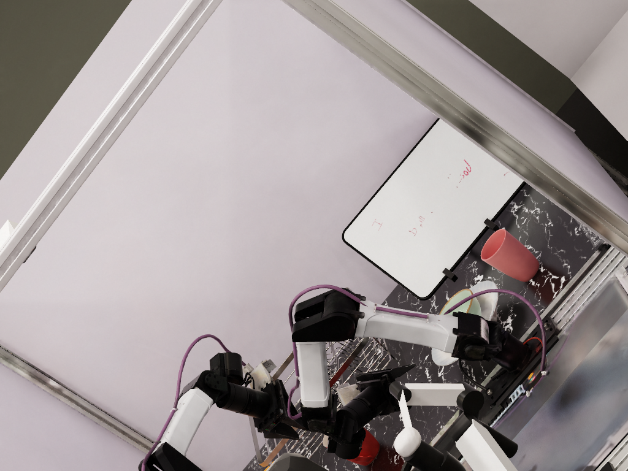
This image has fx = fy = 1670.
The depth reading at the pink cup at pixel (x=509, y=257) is 3.43m.
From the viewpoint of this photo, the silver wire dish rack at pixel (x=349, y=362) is 3.73m away.
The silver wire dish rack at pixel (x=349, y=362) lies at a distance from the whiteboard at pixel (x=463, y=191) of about 0.47m.
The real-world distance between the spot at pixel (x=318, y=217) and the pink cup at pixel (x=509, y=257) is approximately 0.70m.
